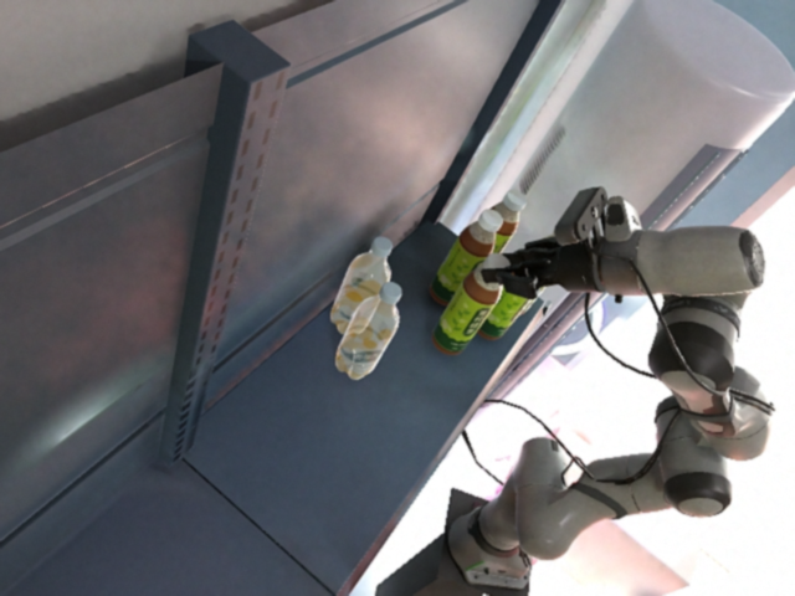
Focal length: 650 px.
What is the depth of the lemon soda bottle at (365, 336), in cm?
96.0
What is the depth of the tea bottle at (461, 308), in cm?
104.3
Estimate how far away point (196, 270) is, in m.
0.57
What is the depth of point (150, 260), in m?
0.51
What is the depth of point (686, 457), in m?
1.09
